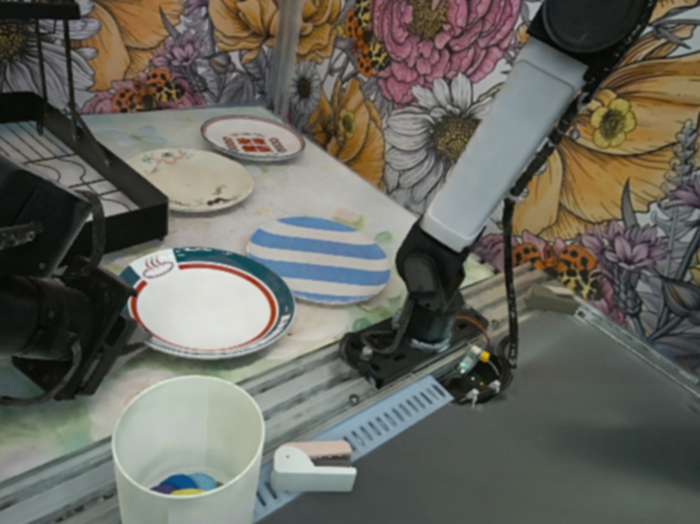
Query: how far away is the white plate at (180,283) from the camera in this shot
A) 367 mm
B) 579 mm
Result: B
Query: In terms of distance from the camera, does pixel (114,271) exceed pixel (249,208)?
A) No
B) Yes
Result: A
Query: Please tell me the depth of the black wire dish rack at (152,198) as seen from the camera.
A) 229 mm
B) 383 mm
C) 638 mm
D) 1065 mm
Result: C
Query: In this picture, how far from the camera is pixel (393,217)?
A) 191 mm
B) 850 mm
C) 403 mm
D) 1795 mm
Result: B
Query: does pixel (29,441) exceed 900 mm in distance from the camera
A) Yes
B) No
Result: B
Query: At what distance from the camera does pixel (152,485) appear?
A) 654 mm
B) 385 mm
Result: B
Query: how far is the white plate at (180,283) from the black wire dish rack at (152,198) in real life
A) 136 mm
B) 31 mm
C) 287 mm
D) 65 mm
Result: A
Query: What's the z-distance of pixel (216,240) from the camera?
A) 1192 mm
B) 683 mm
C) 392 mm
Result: B
